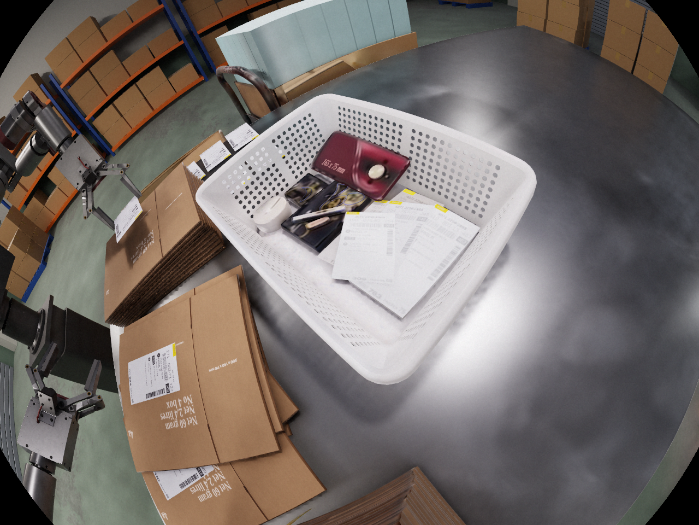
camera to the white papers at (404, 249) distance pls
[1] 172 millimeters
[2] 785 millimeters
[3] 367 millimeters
[3] 367 millimeters

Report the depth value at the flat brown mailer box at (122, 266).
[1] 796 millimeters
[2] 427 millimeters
[2] 427 millimeters

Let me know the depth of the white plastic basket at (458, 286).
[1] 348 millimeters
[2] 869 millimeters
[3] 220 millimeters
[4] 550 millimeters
[3] 220 millimeters

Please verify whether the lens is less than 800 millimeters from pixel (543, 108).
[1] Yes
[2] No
[1] Yes

